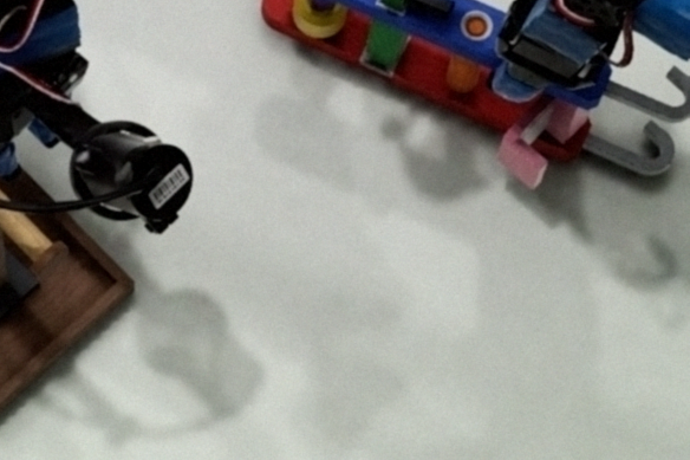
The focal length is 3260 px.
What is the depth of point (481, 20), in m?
1.527
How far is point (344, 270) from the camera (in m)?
1.566
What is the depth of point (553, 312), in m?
1.557
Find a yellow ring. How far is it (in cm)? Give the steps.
Location: (336, 18)
Endpoints: (294, 6), (341, 27)
Span in pixels = √((341 - 294)² + (27 - 6)²) = 51 px
Physical span ≈ 2.6 cm
Depth = focal length × physical span / span in pixels = 3260 × 2.6 / 51 = 166.2 cm
